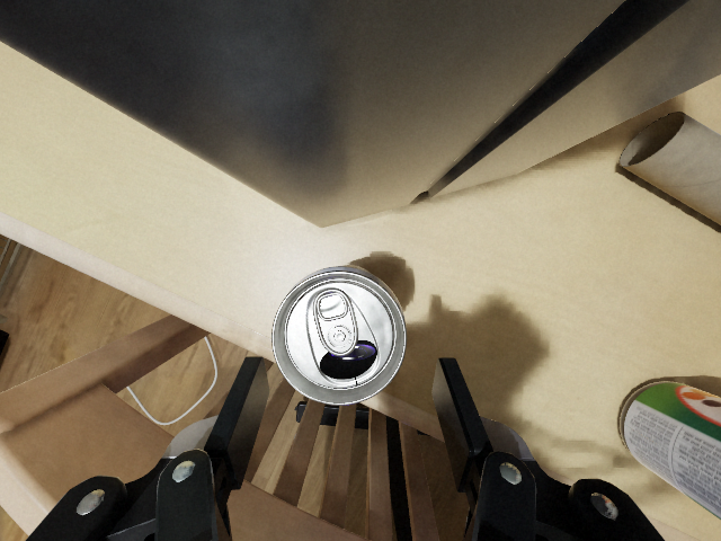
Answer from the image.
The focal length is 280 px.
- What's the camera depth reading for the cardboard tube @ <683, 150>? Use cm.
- 21.3 centimeters
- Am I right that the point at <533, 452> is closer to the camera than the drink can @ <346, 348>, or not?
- no
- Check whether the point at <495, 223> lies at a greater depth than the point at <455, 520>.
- no
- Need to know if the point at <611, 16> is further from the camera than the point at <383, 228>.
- no
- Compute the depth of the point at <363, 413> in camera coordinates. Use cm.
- 96.2 centimeters
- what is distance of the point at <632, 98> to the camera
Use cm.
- 11.6 centimeters
